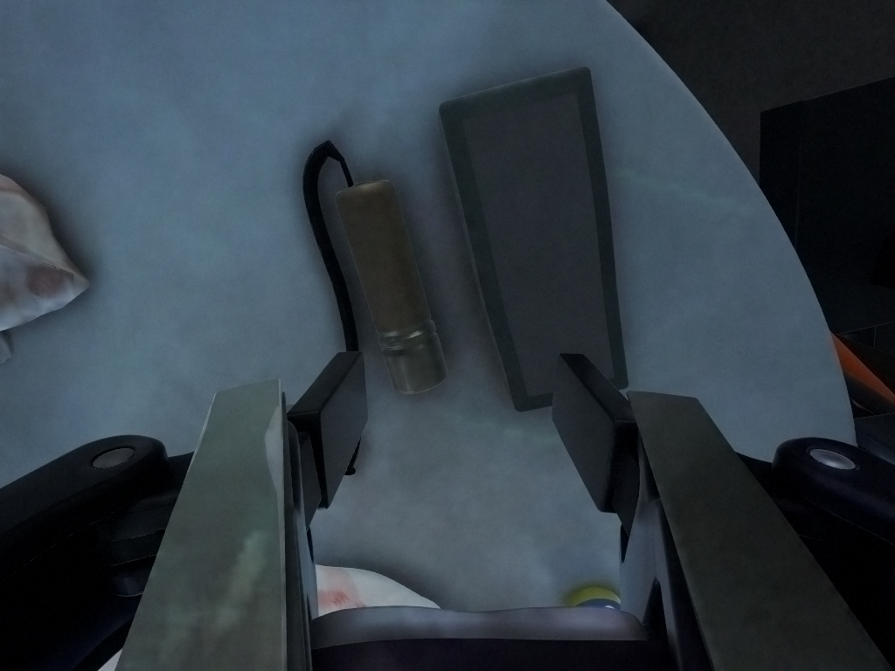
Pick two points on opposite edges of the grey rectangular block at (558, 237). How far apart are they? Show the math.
True size ~ 5.4 cm
Endpoints: (470, 258), (611, 225)
Size in the image = sqrt((611 - 470)**2 + (258 - 225)**2) = 145 px
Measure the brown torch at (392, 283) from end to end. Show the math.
True size ~ 8.8 cm
Endpoints: (361, 182), (426, 390)
Size in the image = sqrt((426 - 361)**2 + (390 - 182)**2) = 218 px
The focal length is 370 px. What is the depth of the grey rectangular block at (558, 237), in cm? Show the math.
Depth = focal length * true size / size in the image = 370 * 5.4 / 145 = 13.8 cm
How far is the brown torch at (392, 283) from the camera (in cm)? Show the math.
Depth = focal length * true size / size in the image = 370 * 8.8 / 218 = 14.9 cm
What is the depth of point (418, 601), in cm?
21.3
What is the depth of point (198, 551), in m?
0.030
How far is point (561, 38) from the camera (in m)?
0.146
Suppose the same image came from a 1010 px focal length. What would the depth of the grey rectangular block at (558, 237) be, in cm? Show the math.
Depth = focal length * true size / size in the image = 1010 * 5.4 / 145 = 37.6 cm
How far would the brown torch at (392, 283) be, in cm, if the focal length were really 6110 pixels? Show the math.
Depth = focal length * true size / size in the image = 6110 * 8.8 / 218 = 246.6 cm
